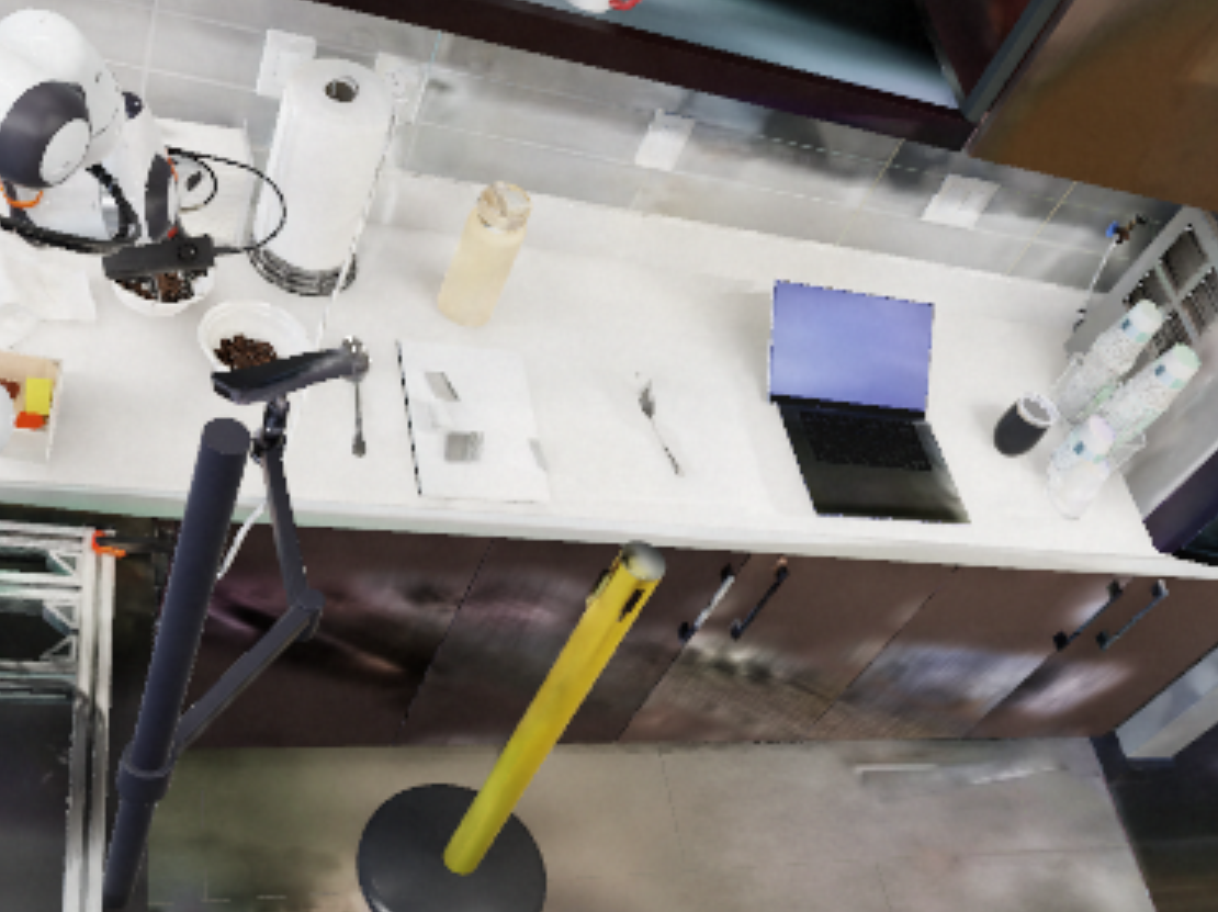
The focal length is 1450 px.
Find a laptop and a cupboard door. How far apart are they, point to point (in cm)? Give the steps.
Laptop: at (834, 409), depth: about 260.8 cm
Cupboard door: at (719, 693), depth: about 285.6 cm
Gap in the image plane: about 57.4 cm
Depth gap = 285.6 - 260.8 = 24.8 cm
Straight-line distance = sqrt(gap in the image plane^2 + depth gap^2) = sqrt(57.4^2 + 24.8^2) = 62.5 cm
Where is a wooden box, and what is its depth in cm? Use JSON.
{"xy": [27, 449], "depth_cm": 185.4}
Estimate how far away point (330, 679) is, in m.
2.463
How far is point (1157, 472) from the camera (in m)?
2.804
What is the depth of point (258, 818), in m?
2.632
